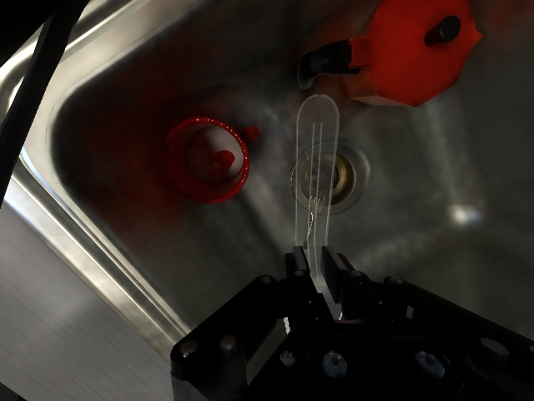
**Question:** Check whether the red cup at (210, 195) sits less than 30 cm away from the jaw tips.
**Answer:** yes

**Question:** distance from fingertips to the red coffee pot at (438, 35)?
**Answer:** 20.3 cm

